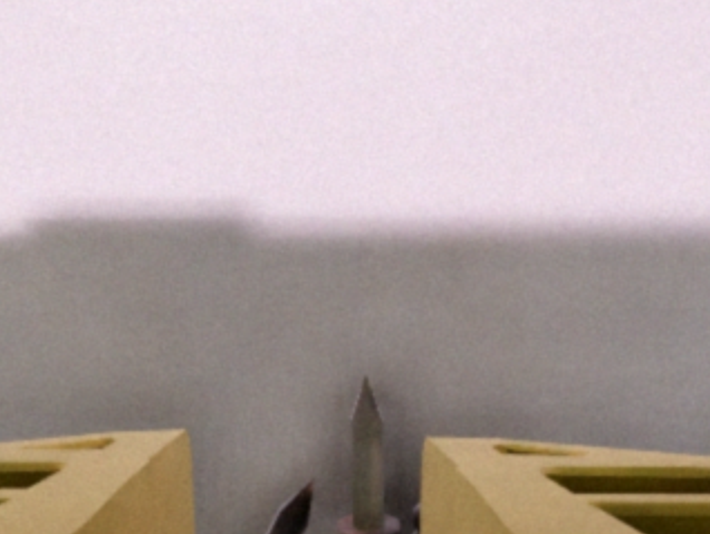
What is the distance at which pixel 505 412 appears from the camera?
0.320 feet

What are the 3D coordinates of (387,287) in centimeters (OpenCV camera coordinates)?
(0.3, 0.2, 9.4)

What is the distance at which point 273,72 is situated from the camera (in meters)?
0.088

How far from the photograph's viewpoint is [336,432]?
9.8cm

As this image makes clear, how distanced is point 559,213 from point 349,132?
0.062ft

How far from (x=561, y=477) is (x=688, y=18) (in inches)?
1.78

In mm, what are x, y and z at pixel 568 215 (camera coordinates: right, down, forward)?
(18, -4, 92)

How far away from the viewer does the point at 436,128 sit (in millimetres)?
89

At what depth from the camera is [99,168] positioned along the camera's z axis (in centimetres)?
9.0

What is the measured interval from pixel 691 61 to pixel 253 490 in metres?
0.053

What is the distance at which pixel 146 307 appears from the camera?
9.4 centimetres

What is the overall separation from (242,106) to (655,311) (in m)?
0.040

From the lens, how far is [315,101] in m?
0.088

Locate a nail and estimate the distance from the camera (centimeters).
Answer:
(362, 530), 9.6 centimeters

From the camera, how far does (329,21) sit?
86mm
